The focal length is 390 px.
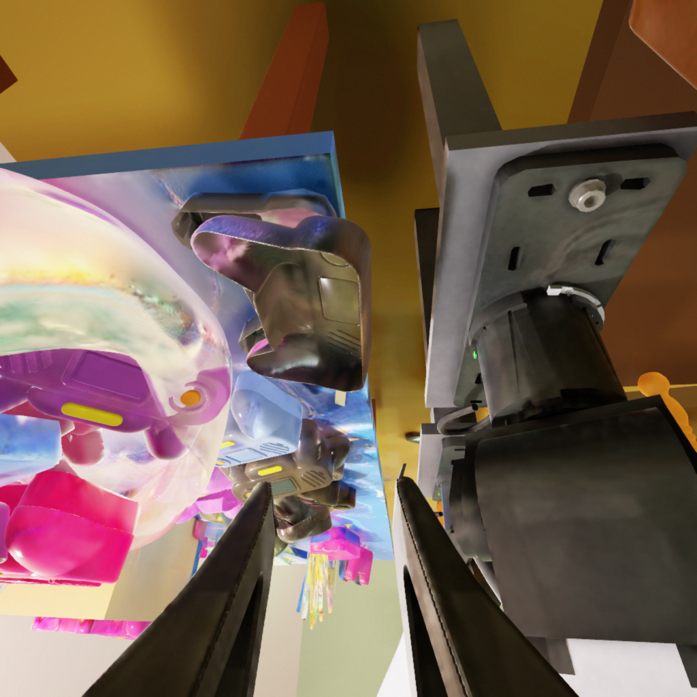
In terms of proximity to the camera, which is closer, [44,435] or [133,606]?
[44,435]

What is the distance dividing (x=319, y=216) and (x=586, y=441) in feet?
0.447

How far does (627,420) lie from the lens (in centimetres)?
13.9

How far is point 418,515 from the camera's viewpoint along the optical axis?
0.269ft

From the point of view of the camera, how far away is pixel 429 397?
31.8cm

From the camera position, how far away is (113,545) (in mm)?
212

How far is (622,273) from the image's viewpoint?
0.620 ft

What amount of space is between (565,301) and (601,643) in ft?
0.468

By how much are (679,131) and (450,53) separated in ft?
1.262

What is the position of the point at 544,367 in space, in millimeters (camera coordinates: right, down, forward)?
(90, 9, 177)

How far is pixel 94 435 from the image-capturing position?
1.031 ft

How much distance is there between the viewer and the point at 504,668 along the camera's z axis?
51 millimetres

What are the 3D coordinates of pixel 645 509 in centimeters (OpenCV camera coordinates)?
(9.1, 4.9, 11.8)

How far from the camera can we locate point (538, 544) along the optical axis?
0.131m

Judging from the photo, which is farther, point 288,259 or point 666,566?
point 288,259

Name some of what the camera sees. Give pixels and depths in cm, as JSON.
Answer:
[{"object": "pink toy", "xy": [92, 548], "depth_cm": 20.0}]

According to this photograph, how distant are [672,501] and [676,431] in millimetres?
37

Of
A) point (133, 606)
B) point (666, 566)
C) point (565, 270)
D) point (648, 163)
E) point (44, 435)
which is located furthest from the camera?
point (133, 606)
